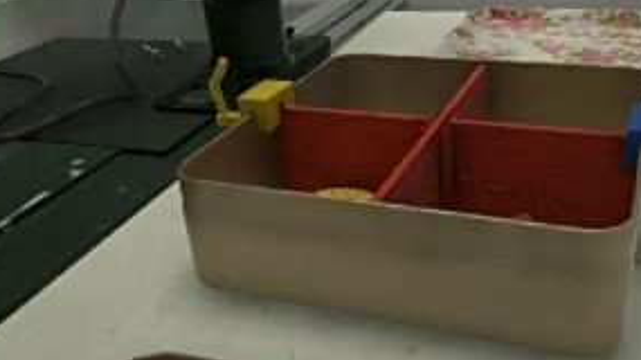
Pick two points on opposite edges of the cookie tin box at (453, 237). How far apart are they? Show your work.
Physical size ≈ 17.5 cm
Edge pixels: (184, 214), (634, 253)
Size in the image = √((634 - 184)² + (253 - 214)²) = 452 px
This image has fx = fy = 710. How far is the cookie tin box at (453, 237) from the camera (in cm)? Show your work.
Depth = focal length × physical size / size in the image = 710 × 17.5 / 452 = 27.5 cm
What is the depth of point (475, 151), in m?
0.336
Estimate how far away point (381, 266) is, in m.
0.272
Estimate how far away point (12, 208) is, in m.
0.396
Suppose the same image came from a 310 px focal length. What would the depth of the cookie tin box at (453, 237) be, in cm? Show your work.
Depth = focal length × physical size / size in the image = 310 × 17.5 / 452 = 12.0 cm
